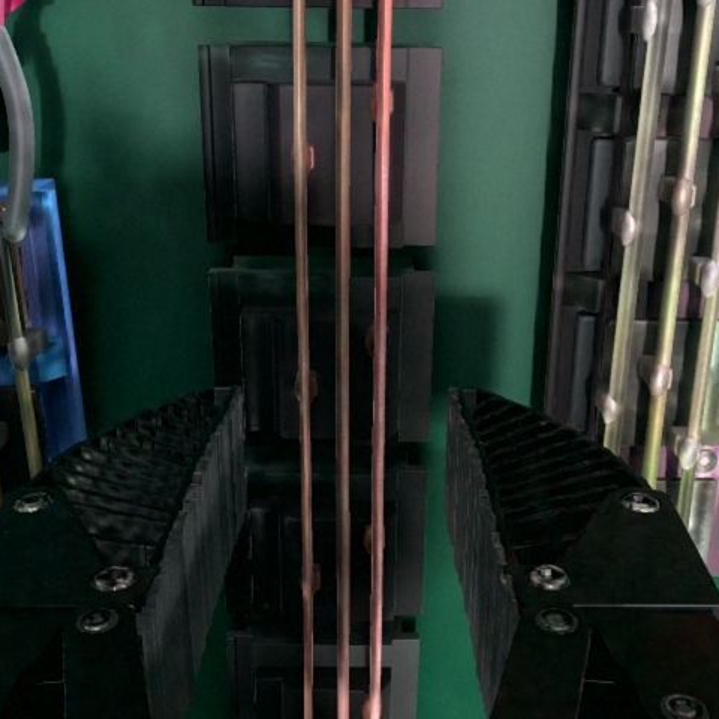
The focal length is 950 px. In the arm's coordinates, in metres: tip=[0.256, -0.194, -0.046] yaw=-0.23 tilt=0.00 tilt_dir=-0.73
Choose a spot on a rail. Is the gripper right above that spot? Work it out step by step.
Rail: at (307, 125)
Going straight down, the gripper lands at: (348, 375)
Error right in the picture ~ -0.009 m
Error up in the picture ~ 0.054 m
Picture right, in the arm's axes = (cos(yaw), sin(yaw)) = (cos(-0.23), sin(-0.23)) = (0.974, -0.228)
Picture up, in the arm's axes = (-sin(yaw), cos(yaw)) = (0.228, 0.974)
Move = error right * picture right + error up * picture up = -0.009 * (0.974, -0.228) + 0.054 * (0.228, 0.974) = (0.004, 0.055) m
Goal = tip + move = (0.256, -0.194) + (0.004, 0.055) = (0.260, -0.139) m
Length of the move = sqrt(0.004**2 + 0.055**2) = 0.055 m
Lined up (within 0.02 m)? 0.055 >= 0.02, so no
